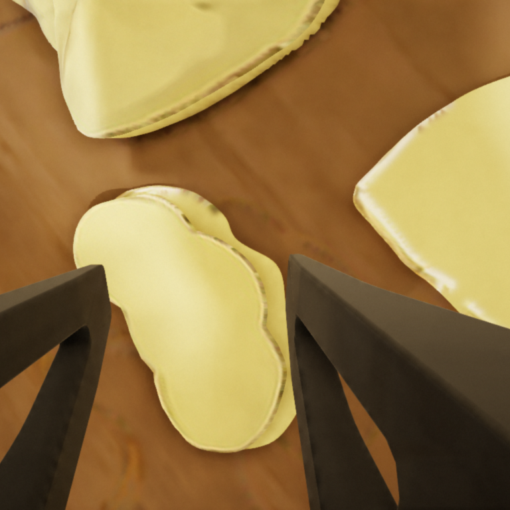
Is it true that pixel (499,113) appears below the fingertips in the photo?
no

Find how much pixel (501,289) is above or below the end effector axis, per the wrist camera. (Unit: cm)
3.3 centimeters down

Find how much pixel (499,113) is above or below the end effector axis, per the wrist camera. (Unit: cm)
2.0 centimeters up

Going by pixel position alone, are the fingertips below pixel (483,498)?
no

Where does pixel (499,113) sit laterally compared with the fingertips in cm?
10.4 centimeters to the right

